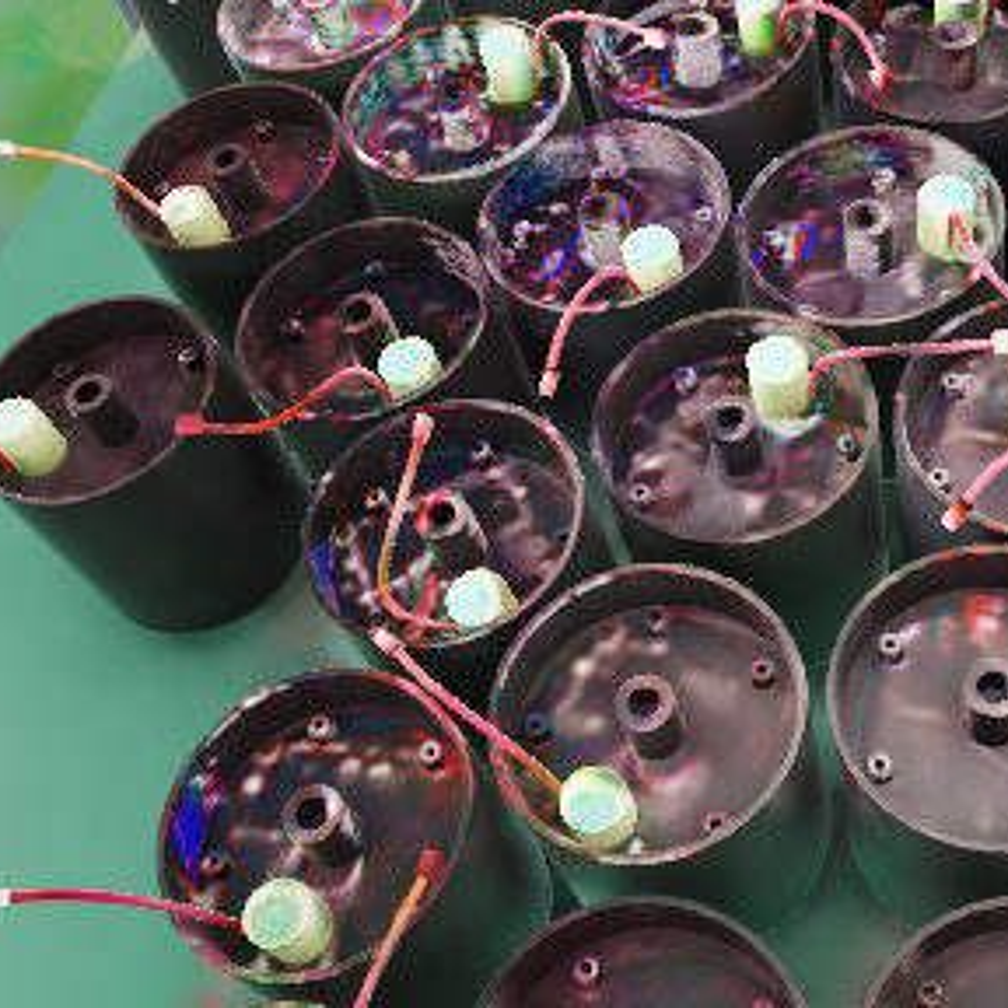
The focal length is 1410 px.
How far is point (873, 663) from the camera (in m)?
0.34
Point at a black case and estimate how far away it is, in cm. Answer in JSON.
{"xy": [148, 502], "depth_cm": 39.2}
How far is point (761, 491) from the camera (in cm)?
37.2
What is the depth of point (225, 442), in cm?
40.6
